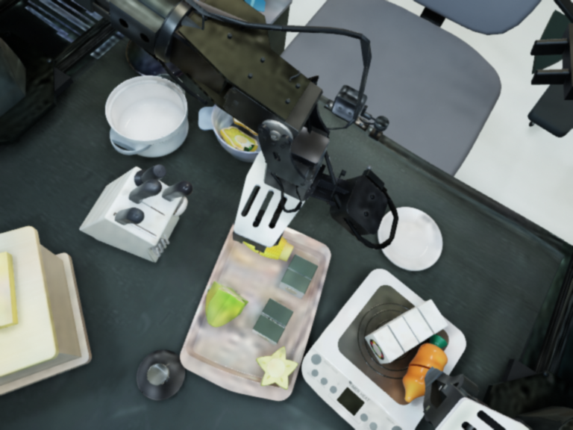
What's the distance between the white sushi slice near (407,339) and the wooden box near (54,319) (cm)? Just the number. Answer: 40.5
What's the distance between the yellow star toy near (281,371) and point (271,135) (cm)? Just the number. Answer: 31.3
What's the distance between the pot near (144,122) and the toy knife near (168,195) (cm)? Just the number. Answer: 23.5
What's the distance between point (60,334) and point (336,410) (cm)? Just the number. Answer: 33.4
